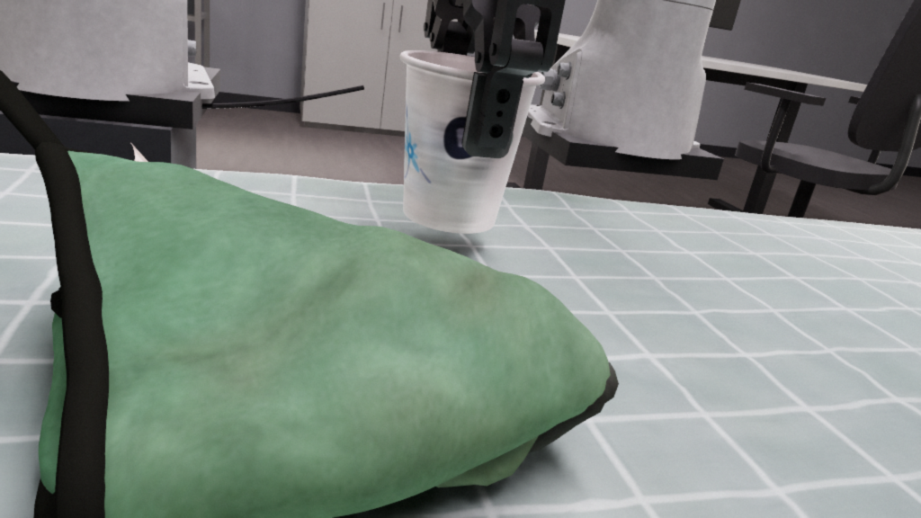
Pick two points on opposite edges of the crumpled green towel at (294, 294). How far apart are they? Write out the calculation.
Real size: about 12.9 cm
Endpoints: (51, 294), (551, 294)
Apparent size = 551 - 51 = 500 px
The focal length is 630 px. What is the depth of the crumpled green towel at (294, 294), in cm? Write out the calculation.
Distance = focal length * real size / apparent size = 630 * 12.9 / 500 = 16.3 cm
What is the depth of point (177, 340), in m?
0.146
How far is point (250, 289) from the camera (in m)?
0.166
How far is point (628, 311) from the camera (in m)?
0.308
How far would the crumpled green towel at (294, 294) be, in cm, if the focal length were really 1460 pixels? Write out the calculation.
Distance = focal length * real size / apparent size = 1460 * 12.9 / 500 = 37.7 cm
